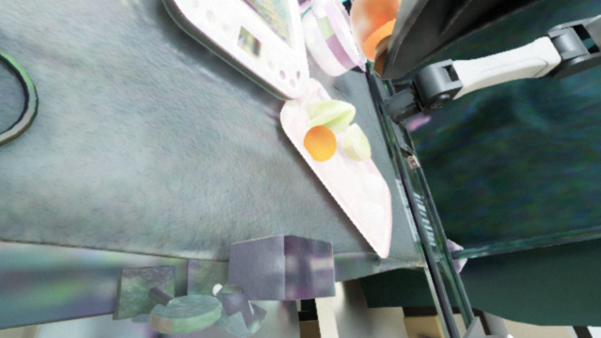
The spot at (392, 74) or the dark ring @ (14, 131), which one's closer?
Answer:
dark ring @ (14, 131)
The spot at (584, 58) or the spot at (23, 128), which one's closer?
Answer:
spot at (23, 128)
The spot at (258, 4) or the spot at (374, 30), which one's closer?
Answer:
spot at (374, 30)
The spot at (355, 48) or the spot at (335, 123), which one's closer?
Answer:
spot at (335, 123)
